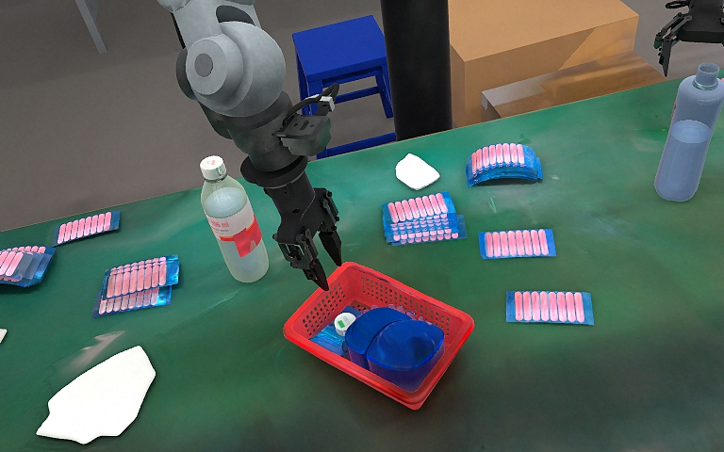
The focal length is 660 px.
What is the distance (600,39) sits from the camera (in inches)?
89.33

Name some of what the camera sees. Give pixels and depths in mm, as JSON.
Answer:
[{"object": "translucent bottle", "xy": [682, 150], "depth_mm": 975}, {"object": "clear bottle", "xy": [238, 215], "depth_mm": 935}, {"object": "white cloth", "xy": [103, 390], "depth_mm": 918}, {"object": "red plastic basket", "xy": [351, 287], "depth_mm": 976}]

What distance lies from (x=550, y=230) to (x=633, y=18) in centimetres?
154.8

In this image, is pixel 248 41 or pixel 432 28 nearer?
pixel 248 41

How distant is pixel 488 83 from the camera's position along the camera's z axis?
7.434 feet

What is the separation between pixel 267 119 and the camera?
0.680m

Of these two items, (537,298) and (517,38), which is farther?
(517,38)

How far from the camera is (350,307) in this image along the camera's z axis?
970 mm

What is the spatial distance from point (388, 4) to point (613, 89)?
3.898 feet

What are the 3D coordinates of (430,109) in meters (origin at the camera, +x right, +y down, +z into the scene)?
(0.143, -0.243, 1.367)

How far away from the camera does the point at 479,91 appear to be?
2.279 m

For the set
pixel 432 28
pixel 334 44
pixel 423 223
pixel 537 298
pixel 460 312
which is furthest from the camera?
pixel 334 44

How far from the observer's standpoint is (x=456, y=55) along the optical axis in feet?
7.337

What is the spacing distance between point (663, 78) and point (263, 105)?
1860 mm

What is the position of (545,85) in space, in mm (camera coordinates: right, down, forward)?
(614, -472, 2195)

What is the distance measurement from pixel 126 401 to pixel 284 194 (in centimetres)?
40.0

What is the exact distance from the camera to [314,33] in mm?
2199

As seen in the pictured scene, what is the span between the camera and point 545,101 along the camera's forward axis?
2.137 metres
